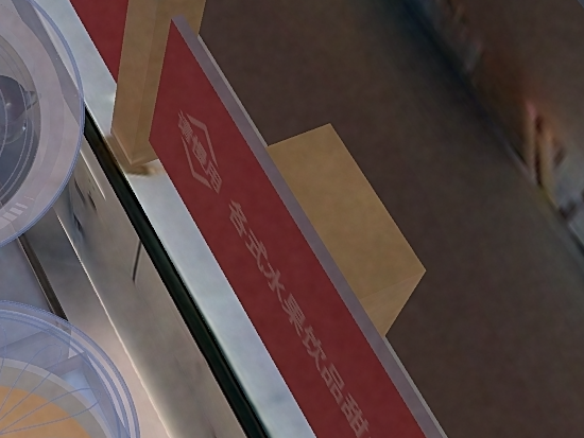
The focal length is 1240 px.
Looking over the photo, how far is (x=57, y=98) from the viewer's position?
4.583ft

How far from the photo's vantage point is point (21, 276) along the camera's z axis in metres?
1.55

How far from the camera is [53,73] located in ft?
4.53

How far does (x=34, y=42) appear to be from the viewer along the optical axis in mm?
1389

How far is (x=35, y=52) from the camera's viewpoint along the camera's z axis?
4.649ft

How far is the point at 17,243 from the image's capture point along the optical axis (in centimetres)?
157.1

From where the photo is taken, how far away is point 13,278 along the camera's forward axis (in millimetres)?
1545

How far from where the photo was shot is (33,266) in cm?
154.8
